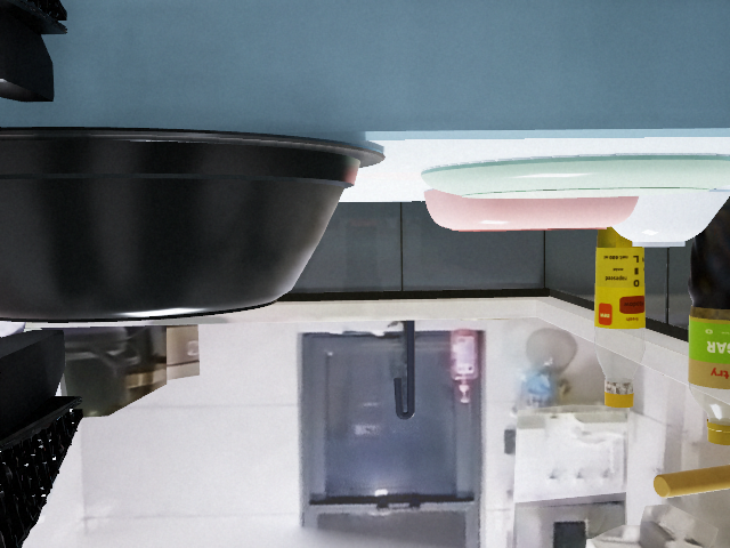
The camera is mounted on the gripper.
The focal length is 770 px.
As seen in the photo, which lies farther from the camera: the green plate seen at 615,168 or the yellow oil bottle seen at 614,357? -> yellow oil bottle
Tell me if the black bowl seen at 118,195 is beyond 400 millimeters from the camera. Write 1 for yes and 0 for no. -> 0
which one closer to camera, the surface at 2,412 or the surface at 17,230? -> surface at 2,412
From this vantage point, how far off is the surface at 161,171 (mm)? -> 177
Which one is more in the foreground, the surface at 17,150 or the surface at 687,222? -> surface at 17,150
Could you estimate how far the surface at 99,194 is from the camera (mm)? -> 178
